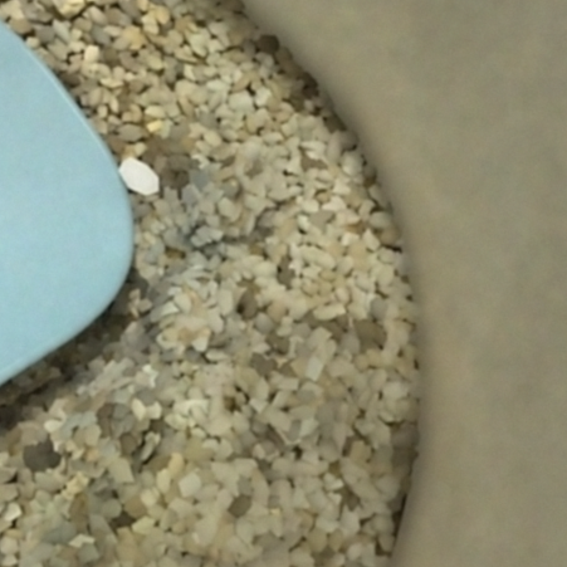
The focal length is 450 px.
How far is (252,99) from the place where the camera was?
100 millimetres

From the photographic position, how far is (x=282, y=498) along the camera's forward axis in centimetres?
6.2

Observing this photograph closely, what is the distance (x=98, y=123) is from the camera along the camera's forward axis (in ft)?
0.334

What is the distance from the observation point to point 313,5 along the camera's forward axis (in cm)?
9.1

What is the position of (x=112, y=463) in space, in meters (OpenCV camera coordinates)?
(-0.025, 0.028, 0.064)

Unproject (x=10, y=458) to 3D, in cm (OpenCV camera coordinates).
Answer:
(-4.7, 3.2, 7.4)

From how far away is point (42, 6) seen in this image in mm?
102

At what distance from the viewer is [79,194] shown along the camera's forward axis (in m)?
0.094

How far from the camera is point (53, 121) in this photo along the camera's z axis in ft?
0.315

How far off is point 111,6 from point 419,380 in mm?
94

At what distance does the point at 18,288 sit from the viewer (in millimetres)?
80

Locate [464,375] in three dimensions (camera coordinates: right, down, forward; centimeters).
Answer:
(2.6, 1.5, 6.3)

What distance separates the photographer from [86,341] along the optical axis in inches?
3.68
